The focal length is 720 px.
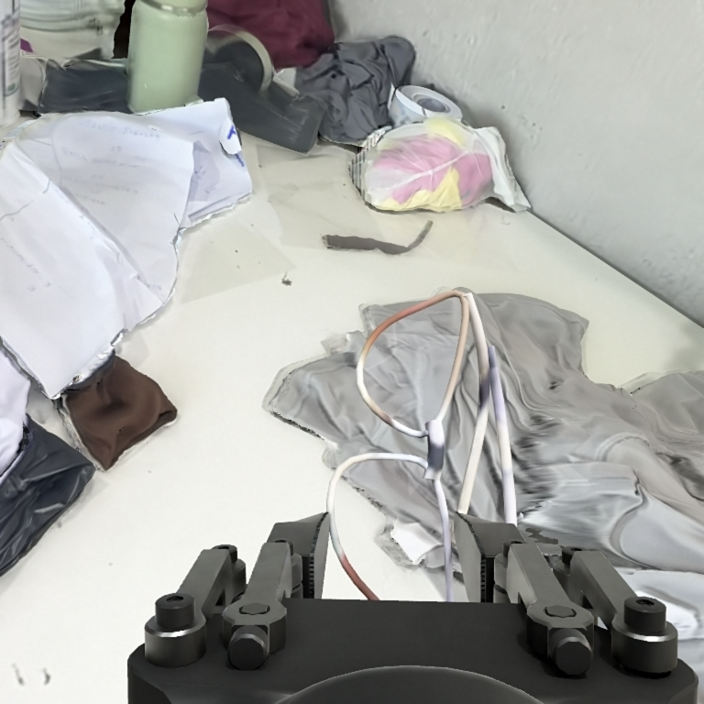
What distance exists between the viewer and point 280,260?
0.748 meters

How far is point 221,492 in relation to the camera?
20.64 inches

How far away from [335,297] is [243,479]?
25.3 centimetres

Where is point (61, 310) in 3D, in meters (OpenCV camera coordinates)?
(-0.218, -0.031, 0.543)

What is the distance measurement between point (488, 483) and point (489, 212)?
50.3 centimetres

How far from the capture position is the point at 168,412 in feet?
1.812

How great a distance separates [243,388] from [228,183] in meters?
0.294

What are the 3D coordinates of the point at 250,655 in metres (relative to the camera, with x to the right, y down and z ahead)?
(-0.016, 0.048, 0.115)

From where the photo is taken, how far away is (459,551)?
8.55 inches

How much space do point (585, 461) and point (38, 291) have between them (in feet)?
1.404

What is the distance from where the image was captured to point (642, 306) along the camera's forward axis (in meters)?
0.906

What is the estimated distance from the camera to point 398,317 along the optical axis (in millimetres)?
256

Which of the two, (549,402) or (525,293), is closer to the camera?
(549,402)

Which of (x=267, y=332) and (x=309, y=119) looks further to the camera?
(x=309, y=119)

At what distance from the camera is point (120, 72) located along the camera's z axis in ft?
2.557

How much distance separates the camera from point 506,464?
0.257 metres

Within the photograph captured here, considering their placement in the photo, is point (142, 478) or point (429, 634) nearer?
point (429, 634)
